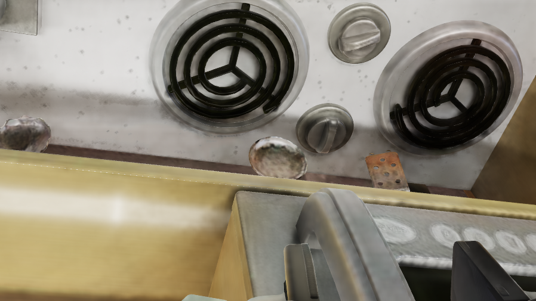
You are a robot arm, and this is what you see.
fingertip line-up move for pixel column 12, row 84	left 244 mm, up 8 mm
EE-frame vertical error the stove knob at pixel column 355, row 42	up 43 mm
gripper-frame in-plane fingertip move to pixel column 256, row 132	left 42 mm, down 42 mm
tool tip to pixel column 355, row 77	369 mm
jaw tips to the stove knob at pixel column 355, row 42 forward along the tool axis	331 mm
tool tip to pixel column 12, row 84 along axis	316 mm
